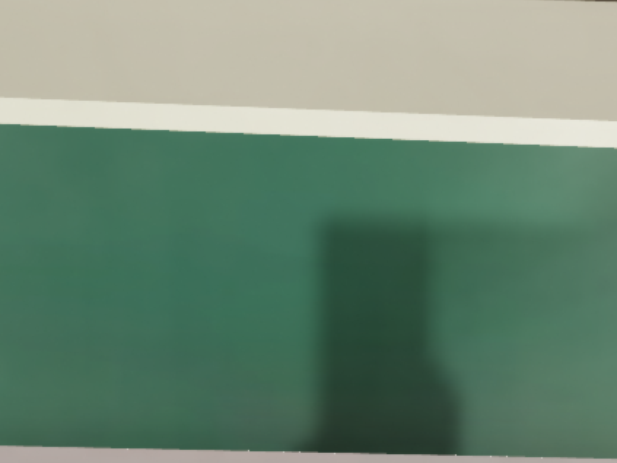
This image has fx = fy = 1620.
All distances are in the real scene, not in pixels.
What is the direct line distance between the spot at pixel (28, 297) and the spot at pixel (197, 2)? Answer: About 0.033 m
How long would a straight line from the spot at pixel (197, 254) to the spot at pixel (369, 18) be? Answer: About 0.029 m
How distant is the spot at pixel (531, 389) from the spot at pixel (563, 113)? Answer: About 0.024 m
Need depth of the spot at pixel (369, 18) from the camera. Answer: About 0.144 m
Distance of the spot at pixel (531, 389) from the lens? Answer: About 0.133 m
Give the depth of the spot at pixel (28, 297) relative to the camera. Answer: About 0.131 m
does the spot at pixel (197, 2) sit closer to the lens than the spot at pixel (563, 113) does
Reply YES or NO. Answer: NO
